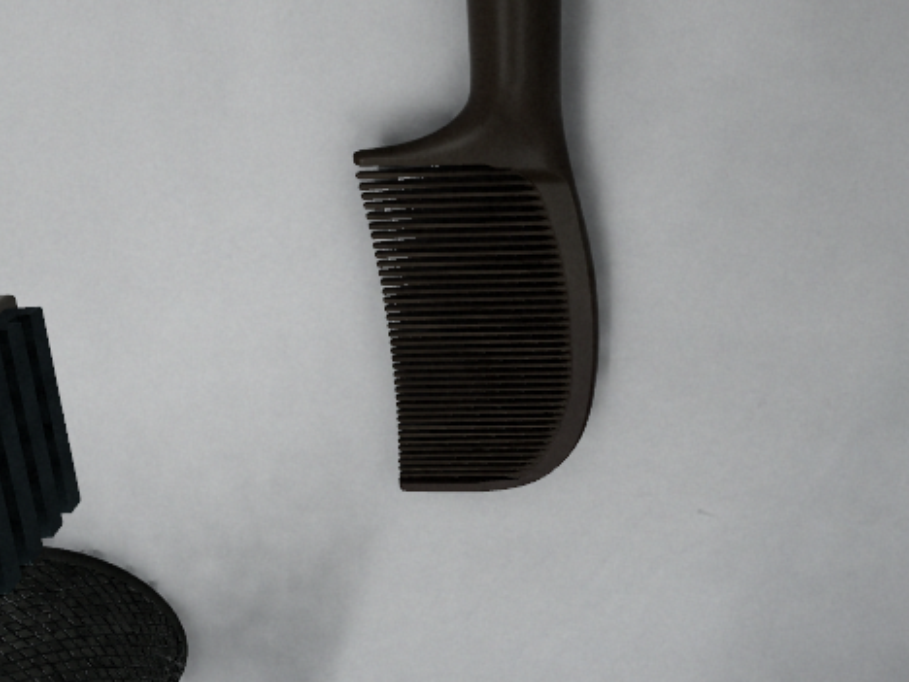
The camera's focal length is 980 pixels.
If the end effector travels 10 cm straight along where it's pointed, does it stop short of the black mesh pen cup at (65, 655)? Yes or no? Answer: Yes
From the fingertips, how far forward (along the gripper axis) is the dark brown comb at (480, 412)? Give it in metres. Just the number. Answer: 0.136
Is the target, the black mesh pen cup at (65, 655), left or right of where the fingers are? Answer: left
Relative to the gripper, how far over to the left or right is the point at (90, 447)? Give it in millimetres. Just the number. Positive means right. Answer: -104
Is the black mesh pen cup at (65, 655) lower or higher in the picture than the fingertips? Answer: Lower
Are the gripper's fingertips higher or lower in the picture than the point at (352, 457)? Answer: Higher
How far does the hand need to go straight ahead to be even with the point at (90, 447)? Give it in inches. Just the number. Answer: 5.7
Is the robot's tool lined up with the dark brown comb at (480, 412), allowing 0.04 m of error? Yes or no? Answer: No
